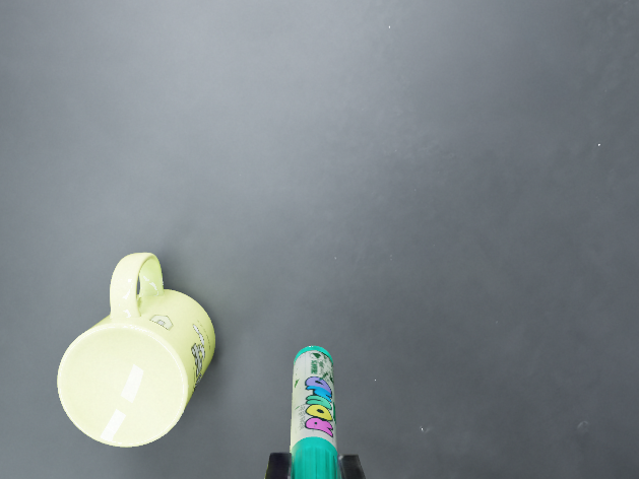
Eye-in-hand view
1. I want to know how far the yellow green mug at pixel (165,350) is from the camera.
0.296 meters
2. what's the real distance the point at (369,161) to the yellow green mug at pixel (165,350)
0.209 meters
3. Does the camera see the point at (184,406) at a greater distance than the point at (516,17)? Yes or no?
no
4. Can you tell how far the point at (40,261) is from the camera?
0.380 meters
5. Roughly how far is the point at (516,17) from the point at (370,125) in the actual scene?
0.136 meters
